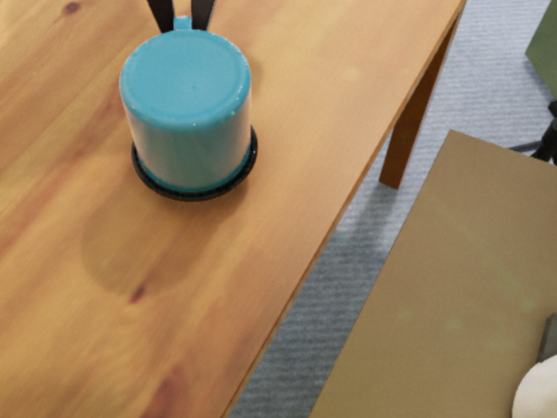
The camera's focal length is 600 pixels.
[request] Hey, which is nearer the camera, the mug @ (168, 74) or the spot at pixel (519, 203)?
[reply] The mug @ (168, 74)
[request] Hey, which is nearer the camera, the spot at pixel (390, 61) or the spot at pixel (276, 371)?
[reply] The spot at pixel (390, 61)
[request] Hey, which is nearer the camera, the spot at pixel (351, 69) or the spot at pixel (425, 143)?
[reply] The spot at pixel (351, 69)
